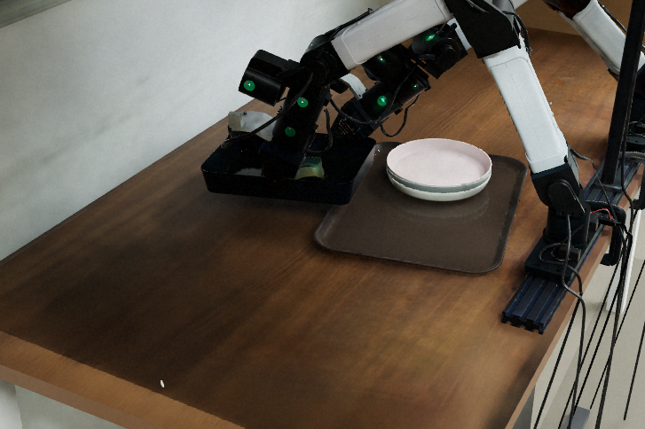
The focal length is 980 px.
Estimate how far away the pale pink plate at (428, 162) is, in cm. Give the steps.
Real span ~ 18.5 cm
Edges: (386, 162), (491, 162)
Apparent span = 491 - 386 = 105 px
Depth = focal length * real span / apparent span = 980 * 18.5 / 105 = 172.7 cm
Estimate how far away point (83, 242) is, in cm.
156.1
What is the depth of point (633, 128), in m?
1.867
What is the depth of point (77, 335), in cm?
134.4
